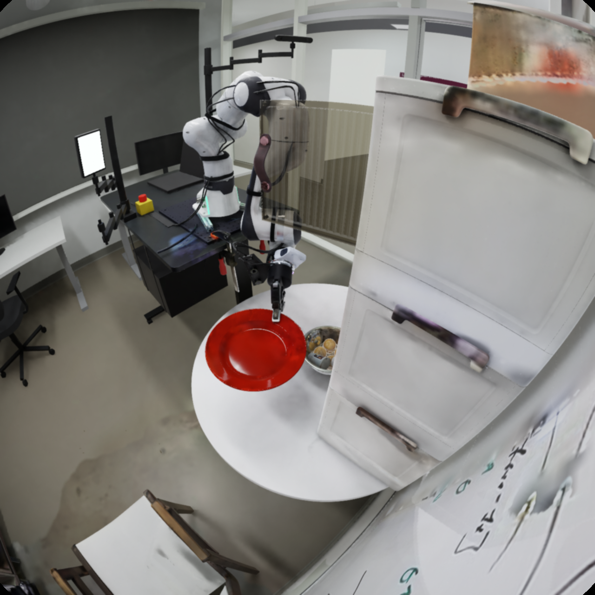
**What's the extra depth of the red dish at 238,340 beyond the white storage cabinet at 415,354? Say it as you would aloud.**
three hundred seventy-four millimetres

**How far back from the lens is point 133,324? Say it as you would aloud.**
two thousand nineteen millimetres

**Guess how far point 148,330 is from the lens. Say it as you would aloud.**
one thousand nine hundred eighty-eight millimetres

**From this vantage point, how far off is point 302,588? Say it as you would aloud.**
six hundred millimetres

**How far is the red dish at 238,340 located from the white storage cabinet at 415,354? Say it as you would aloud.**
five hundred millimetres

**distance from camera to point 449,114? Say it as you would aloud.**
two hundred millimetres

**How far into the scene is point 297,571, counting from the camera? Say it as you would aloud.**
eight hundred seventy-four millimetres

